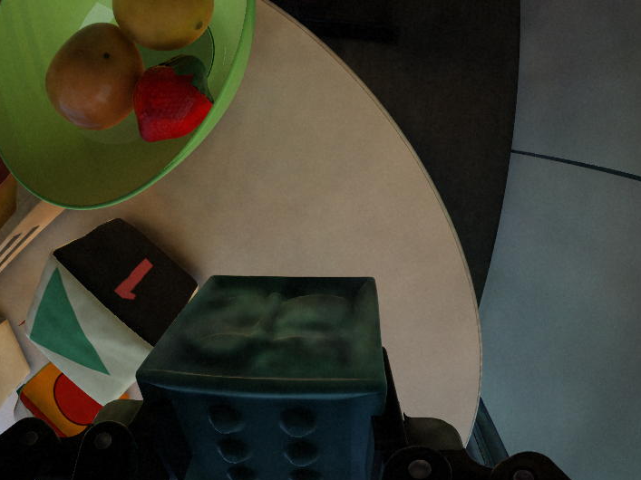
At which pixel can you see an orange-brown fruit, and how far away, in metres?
(76,74), 0.122 metres

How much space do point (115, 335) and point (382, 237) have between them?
161mm

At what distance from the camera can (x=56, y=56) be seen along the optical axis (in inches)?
4.75

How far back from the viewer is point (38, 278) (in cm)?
23.5

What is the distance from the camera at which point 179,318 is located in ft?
0.28

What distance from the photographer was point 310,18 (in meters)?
0.98

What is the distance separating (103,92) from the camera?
13.4 centimetres

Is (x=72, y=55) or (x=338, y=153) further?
(x=338, y=153)

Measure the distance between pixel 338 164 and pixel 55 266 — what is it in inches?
6.50

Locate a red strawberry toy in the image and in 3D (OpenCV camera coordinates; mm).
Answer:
[160, 92], at (-76, -69, 140)

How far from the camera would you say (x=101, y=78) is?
0.426 ft

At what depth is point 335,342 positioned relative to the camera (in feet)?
0.27

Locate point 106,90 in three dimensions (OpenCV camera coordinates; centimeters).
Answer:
(-10.5, -7.2, 13.5)

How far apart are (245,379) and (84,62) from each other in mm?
159

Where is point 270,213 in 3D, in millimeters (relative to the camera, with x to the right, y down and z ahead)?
(-30, -16, 207)

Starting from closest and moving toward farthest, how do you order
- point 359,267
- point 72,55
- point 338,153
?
point 72,55
point 338,153
point 359,267

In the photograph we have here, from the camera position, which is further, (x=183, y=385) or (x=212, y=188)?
(x=212, y=188)

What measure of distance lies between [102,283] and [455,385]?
10.08 inches

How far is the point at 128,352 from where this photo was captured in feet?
0.49
